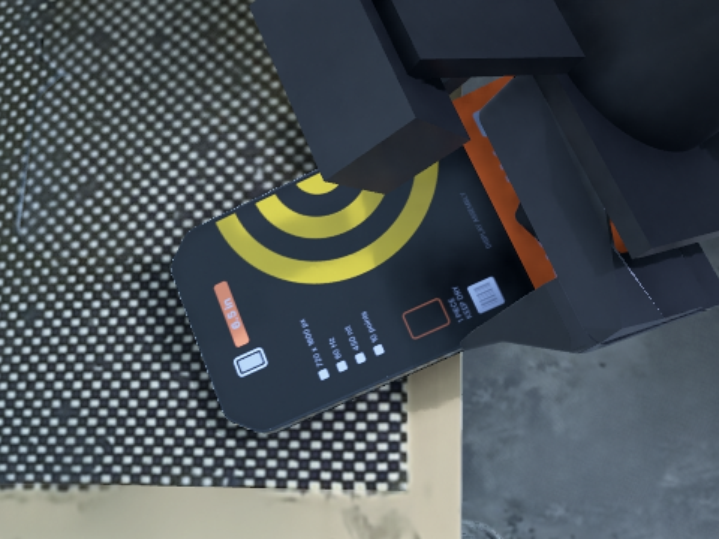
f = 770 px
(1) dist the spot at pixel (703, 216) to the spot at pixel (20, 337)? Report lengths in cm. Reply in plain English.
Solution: Best guess: 27.7 centimeters.
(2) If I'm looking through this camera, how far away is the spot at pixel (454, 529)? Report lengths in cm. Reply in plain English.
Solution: The camera is 28.9 centimeters from the spot at pixel (454, 529).
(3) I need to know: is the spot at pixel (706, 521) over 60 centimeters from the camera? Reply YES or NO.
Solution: YES
